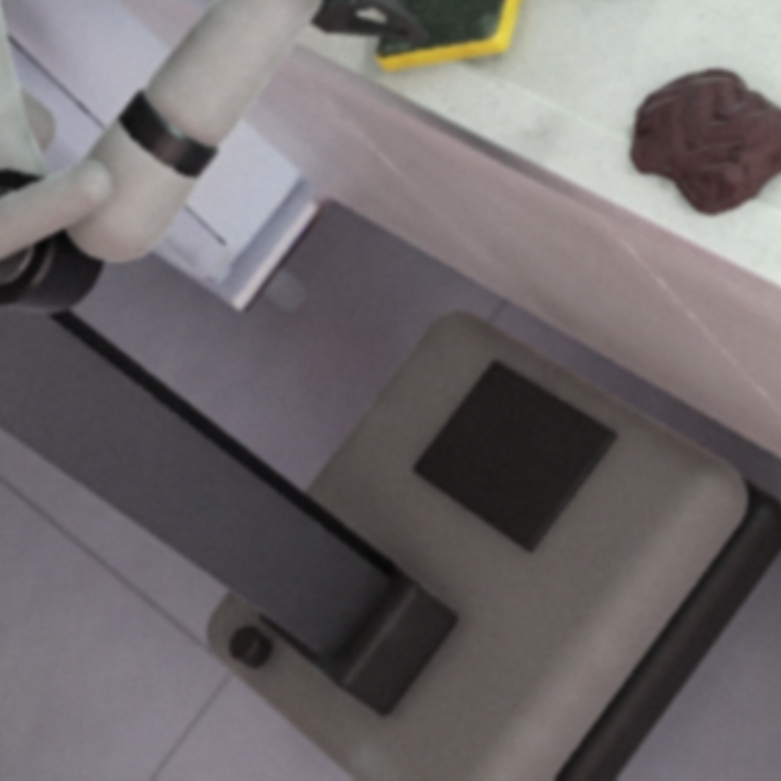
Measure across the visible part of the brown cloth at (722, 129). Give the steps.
Physical size ≈ 9.0 cm
Edge pixels: (679, 192), (750, 91)
Apparent size = √((750 − 679)² + (192 − 91)²) = 123 px
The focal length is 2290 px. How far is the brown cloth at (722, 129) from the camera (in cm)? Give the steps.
Distance = focal length × physical size ÷ apparent size = 2290 × 9.0 ÷ 123 = 167.6 cm
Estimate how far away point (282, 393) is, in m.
2.903
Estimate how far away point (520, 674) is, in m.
2.223
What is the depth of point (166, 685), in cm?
274.6
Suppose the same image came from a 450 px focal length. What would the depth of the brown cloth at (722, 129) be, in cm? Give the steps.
Distance = focal length × physical size ÷ apparent size = 450 × 9.0 ÷ 123 = 32.9 cm
